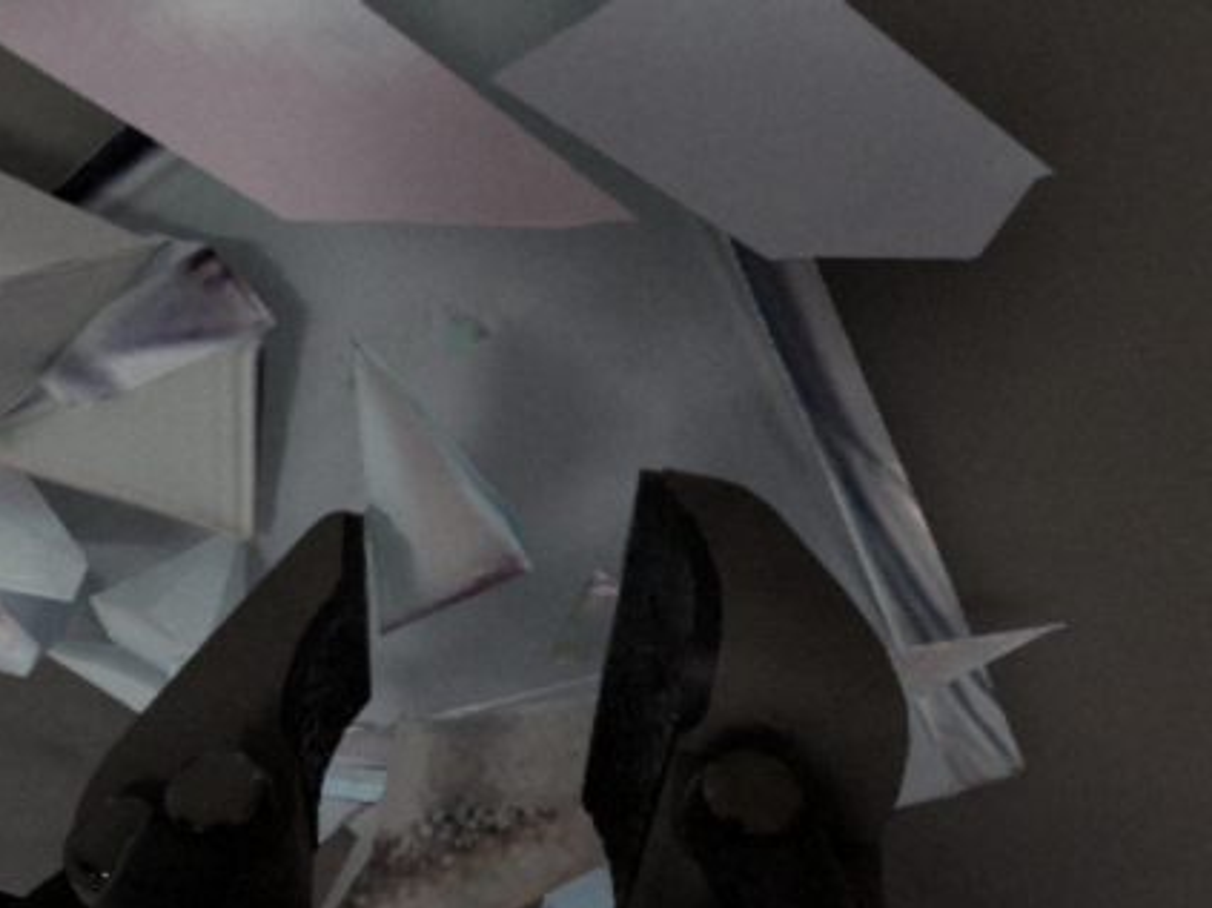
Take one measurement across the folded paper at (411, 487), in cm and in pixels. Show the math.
Actual size ≈ 3.2 cm
Edge pixels: (352, 354), (462, 600)
Apparent size = √((462 - 352)² + (600 - 354)²) = 269 px
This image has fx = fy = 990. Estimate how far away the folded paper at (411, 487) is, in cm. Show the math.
Depth = focal length · actual size / apparent size = 990 · 3.2 / 269 = 11.8 cm
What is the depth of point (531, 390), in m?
0.16
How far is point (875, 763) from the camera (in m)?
0.09
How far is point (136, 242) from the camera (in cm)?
12.7
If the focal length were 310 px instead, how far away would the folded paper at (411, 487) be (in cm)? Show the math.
Depth = focal length · actual size / apparent size = 310 · 3.2 / 269 = 3.7 cm
